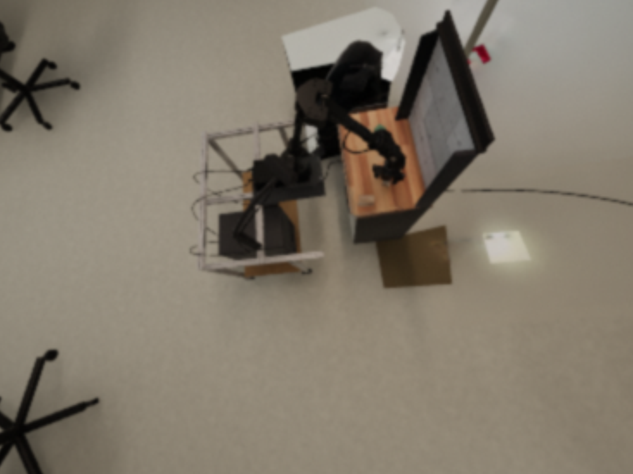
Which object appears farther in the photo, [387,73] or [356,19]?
[356,19]

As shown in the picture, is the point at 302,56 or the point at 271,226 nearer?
the point at 271,226

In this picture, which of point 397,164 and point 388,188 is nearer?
point 397,164

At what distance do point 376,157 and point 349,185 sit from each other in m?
0.14

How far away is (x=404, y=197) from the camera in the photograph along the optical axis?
914 millimetres

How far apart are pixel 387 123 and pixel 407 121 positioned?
0.07 metres

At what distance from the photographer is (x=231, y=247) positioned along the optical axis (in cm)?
101.4

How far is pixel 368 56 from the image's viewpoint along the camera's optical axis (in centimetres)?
96.7

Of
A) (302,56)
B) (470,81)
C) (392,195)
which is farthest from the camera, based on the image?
(302,56)

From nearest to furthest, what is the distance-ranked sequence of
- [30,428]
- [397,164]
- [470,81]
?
[470,81] → [397,164] → [30,428]

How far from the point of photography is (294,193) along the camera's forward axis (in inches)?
36.08

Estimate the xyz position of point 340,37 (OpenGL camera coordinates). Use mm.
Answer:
(110, 897, -1126)

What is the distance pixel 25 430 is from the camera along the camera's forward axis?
1317 mm

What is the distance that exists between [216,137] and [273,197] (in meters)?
0.38

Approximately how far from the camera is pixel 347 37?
112.2cm

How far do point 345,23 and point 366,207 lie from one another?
2.912ft

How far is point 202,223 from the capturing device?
946 mm

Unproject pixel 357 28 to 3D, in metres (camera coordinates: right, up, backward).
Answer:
(0.186, 0.935, -1.125)

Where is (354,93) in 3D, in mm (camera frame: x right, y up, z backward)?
(149, 567, -1013)

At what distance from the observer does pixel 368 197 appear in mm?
896

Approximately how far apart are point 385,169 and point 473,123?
26.3 cm

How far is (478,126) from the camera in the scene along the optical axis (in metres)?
0.54

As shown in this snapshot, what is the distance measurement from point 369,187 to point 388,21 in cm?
80.0
